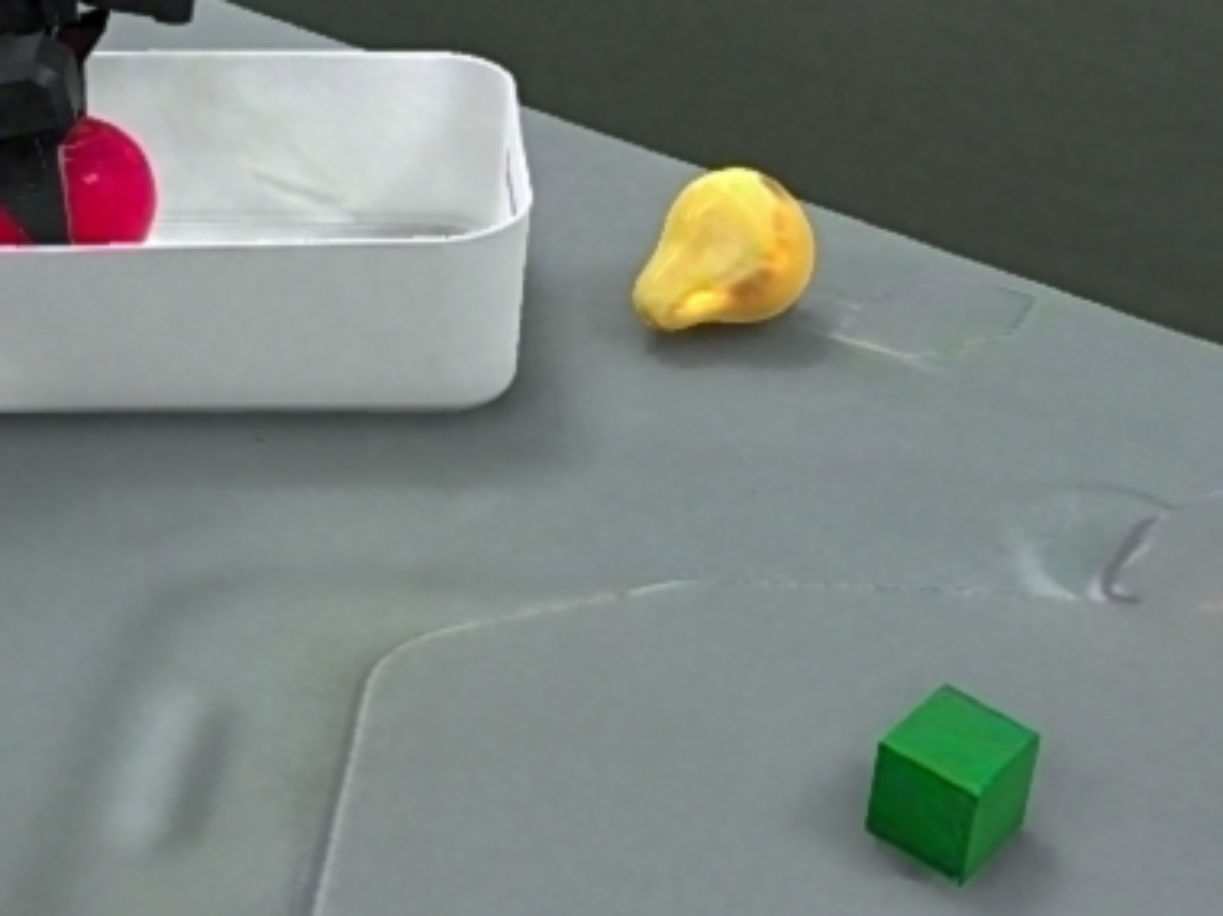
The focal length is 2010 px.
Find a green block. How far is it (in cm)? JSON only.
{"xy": [930, 766], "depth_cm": 65.6}
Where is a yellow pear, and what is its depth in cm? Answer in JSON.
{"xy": [759, 246], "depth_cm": 94.0}
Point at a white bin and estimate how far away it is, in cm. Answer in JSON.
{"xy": [340, 204], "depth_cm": 102.5}
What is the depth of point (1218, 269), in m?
1.766
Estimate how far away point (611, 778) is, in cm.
69.4
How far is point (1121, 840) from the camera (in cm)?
69.3
